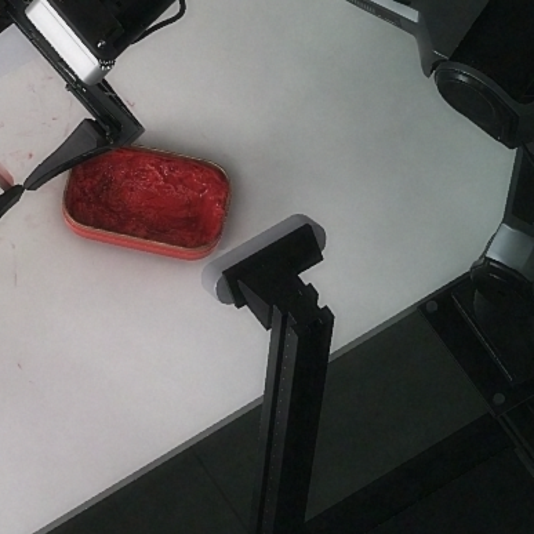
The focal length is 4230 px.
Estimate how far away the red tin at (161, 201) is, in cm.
341.0
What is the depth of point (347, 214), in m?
3.415
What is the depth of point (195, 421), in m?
3.347
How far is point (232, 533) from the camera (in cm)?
410.6
